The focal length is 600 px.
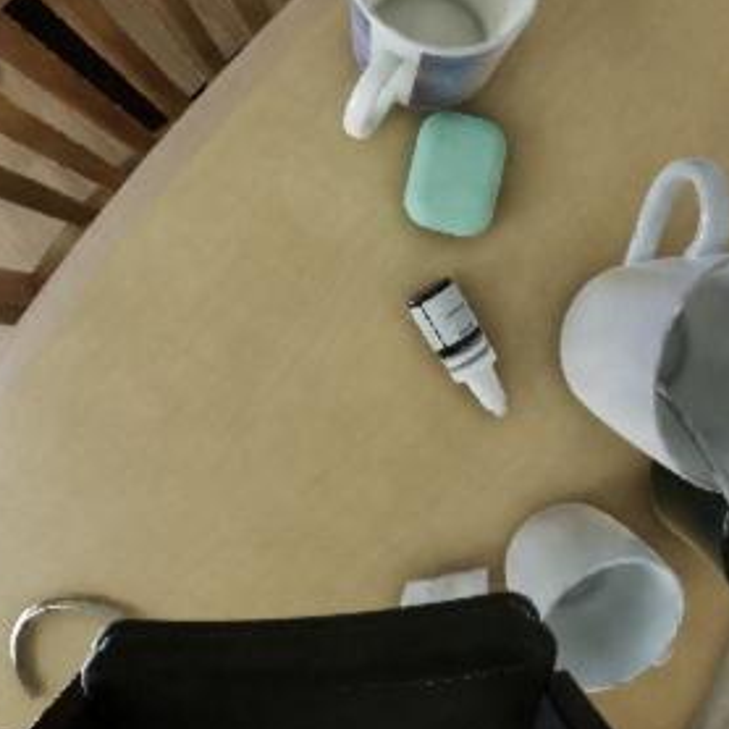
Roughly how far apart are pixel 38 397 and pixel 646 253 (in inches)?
13.26

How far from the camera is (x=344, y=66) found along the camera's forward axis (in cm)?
28.6

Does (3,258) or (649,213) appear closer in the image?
(649,213)

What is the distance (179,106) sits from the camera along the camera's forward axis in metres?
0.446

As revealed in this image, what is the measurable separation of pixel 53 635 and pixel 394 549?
0.235m

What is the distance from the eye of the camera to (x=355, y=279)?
30.4cm

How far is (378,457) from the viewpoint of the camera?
1.044 feet

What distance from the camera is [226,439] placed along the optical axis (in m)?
0.317

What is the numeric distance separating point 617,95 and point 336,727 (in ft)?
1.055

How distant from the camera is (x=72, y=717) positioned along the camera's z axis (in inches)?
3.10

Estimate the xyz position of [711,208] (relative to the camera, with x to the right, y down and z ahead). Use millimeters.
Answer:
(131, -54, 194)

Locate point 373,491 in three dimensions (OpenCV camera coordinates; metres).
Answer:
(0.005, 0.069, 0.321)

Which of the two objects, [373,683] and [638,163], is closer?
[373,683]

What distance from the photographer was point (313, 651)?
9.0cm

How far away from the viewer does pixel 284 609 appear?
33.3cm

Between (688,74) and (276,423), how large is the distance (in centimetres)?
30.8

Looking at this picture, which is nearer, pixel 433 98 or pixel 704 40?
pixel 433 98
